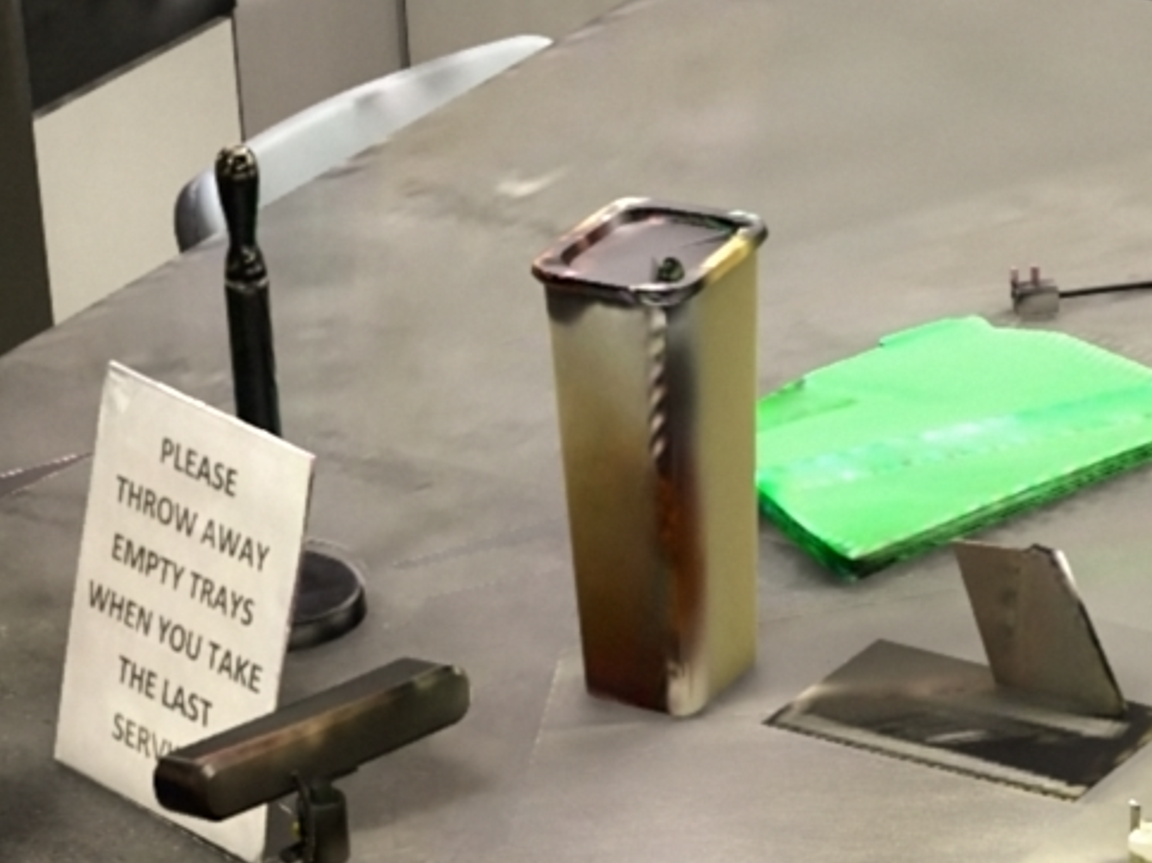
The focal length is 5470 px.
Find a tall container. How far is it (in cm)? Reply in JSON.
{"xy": [638, 253], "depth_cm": 331.9}
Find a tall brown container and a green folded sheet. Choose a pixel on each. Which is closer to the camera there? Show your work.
Tall brown container: pixel (652, 437), depth ≈ 330.8 cm
Green folded sheet: pixel (917, 430), depth ≈ 372.6 cm
Comparison: 330.8 < 372.6
Closer to the camera: tall brown container
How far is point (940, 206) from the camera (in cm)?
411.2
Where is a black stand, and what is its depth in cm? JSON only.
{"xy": [256, 346], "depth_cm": 346.6}
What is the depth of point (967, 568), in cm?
339.5
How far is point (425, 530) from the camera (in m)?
3.669
